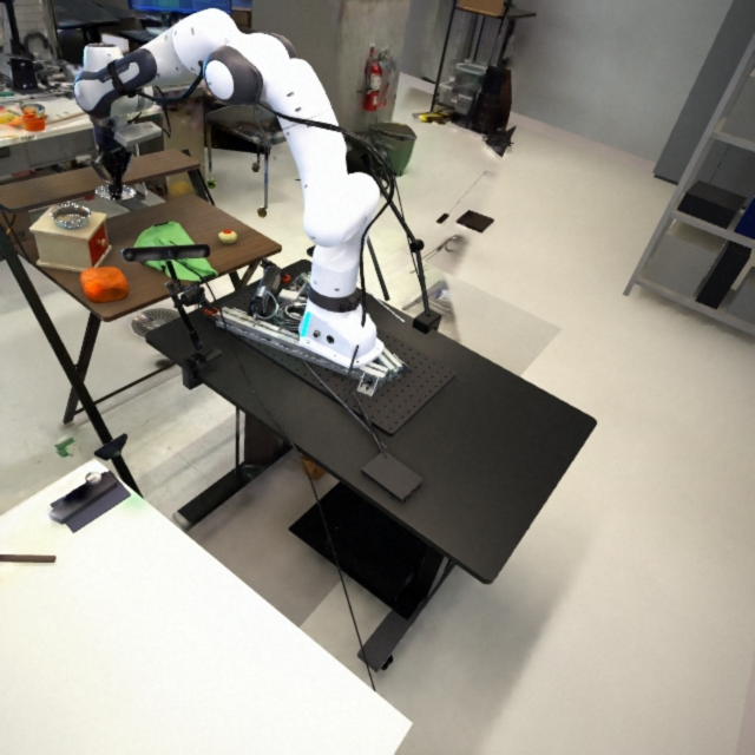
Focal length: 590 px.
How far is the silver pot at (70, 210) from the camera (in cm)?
161.9
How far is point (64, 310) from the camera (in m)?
2.59
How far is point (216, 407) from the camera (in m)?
2.29
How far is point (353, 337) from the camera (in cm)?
138.7
